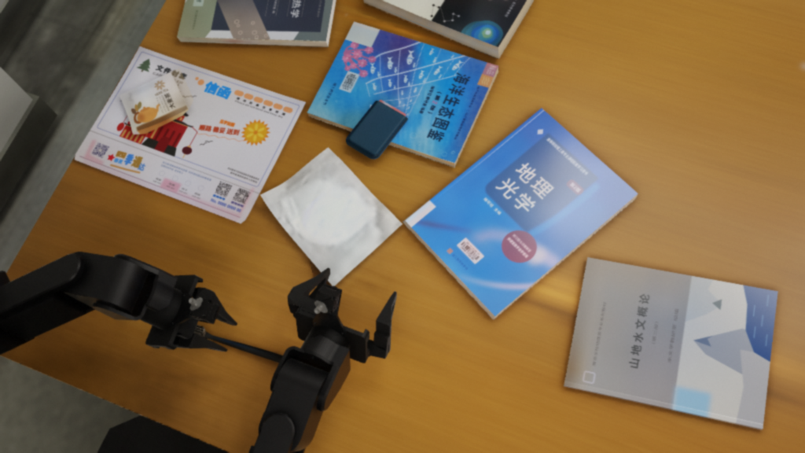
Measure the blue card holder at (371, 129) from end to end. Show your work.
Physical span ≈ 9.3 cm
Edge pixels: (359, 151), (394, 107)
Apparent span = √((394 - 359)² + (151 - 107)²) = 56 px
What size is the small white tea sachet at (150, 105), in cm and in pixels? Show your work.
Physical span ≈ 10.9 cm
Edge pixels: (128, 116), (188, 88)
Apparent span = √((188 - 128)² + (116 - 88)²) = 66 px
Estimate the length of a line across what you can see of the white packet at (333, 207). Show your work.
Physical span ≈ 14.1 cm
Edge pixels: (295, 242), (362, 182)
Apparent span = √((362 - 295)² + (242 - 182)²) = 90 px
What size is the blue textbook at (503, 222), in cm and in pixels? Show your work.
Physical span ≈ 28.6 cm
Edge pixels: (448, 270), (589, 150)
Apparent span = √((589 - 448)² + (270 - 150)²) = 185 px
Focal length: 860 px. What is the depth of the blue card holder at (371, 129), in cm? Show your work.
Depth = focal length × physical span / apparent span = 860 × 9.3 / 56 = 142.8 cm
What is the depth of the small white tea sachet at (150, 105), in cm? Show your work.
Depth = focal length × physical span / apparent span = 860 × 10.9 / 66 = 142.0 cm
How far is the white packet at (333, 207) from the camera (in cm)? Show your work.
Depth = focal length × physical span / apparent span = 860 × 14.1 / 90 = 134.7 cm
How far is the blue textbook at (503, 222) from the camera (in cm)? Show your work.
Depth = focal length × physical span / apparent span = 860 × 28.6 / 185 = 133.0 cm
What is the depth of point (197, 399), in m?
1.243
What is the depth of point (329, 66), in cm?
143.6
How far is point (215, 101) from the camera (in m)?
1.430
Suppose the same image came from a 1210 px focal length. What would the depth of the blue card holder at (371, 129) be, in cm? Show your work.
Depth = focal length × physical span / apparent span = 1210 × 9.3 / 56 = 200.9 cm
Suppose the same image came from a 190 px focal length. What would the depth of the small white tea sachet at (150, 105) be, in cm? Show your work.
Depth = focal length × physical span / apparent span = 190 × 10.9 / 66 = 31.4 cm
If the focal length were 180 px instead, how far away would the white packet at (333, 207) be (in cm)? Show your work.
Depth = focal length × physical span / apparent span = 180 × 14.1 / 90 = 28.2 cm
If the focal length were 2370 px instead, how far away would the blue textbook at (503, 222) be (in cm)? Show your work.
Depth = focal length × physical span / apparent span = 2370 × 28.6 / 185 = 366.4 cm
